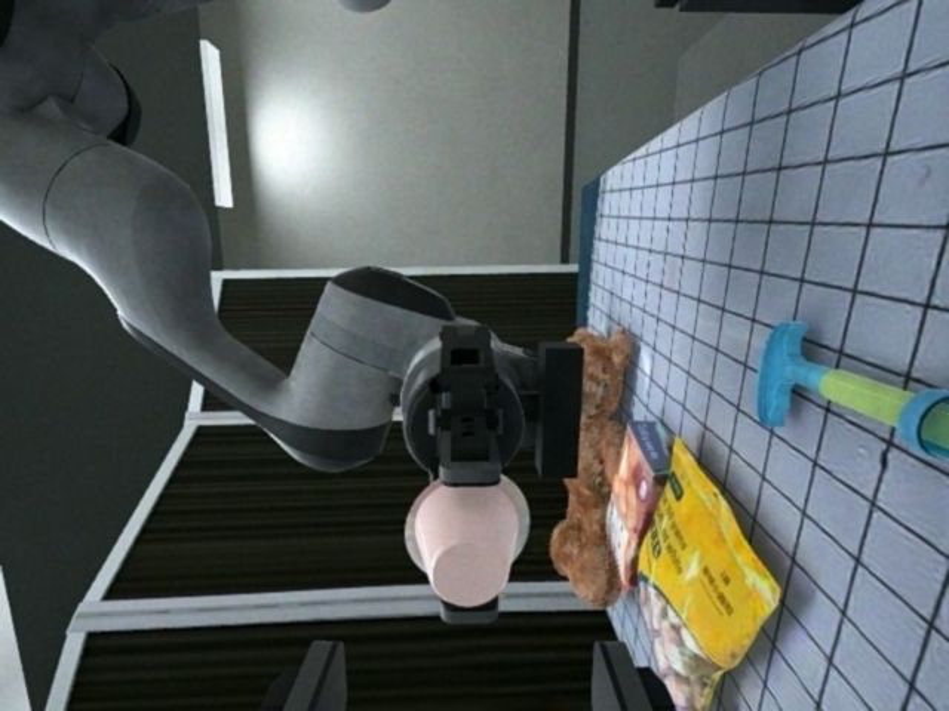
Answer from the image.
In the camera picture, the jaws need to travel toward the spot at pixel <482, 342> by going up.
The Euclidean distance from the gripper fingertips to the spot at pixel <513, 440> is 0.182 m.
In the left-right direction, the spot at pixel <482, 342> is displaced from the claw by 0.005 m to the right.
Measured along the approach axis, the fingertips are short of the spot at pixel <485, 588> by 0.041 m.
I need to move sideways to line up with the spot at pixel <485, 588>, and the move is 0.005 m to the right.
The axial distance from the jaws to the spot at pixel <482, 342> is 0.130 m.
